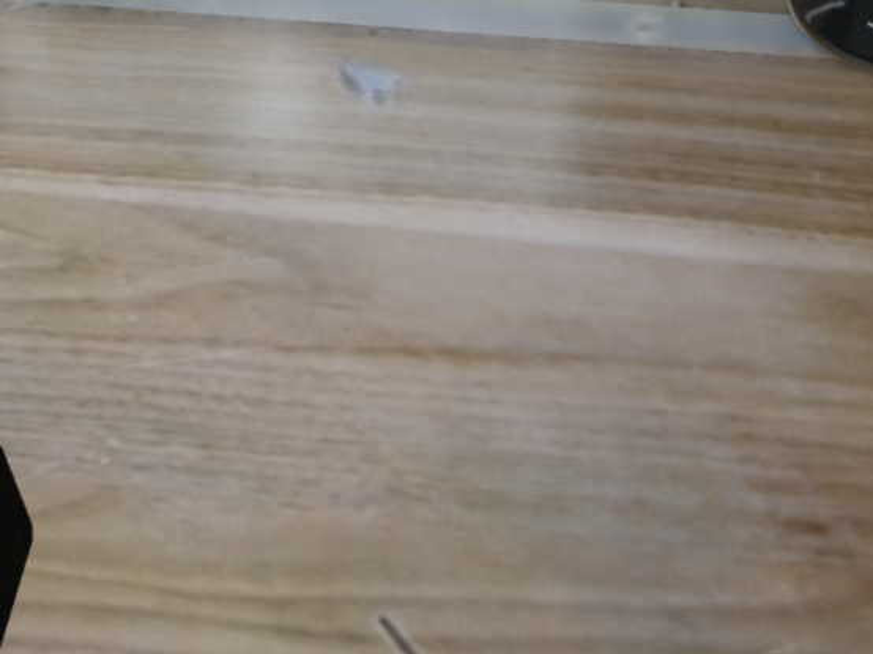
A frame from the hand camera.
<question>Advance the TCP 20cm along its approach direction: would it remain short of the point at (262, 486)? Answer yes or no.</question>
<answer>no</answer>
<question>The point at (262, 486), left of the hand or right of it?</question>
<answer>left</answer>
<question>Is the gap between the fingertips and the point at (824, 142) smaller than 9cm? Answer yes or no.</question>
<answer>no</answer>
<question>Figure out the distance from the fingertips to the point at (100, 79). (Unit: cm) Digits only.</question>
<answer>23.3</answer>
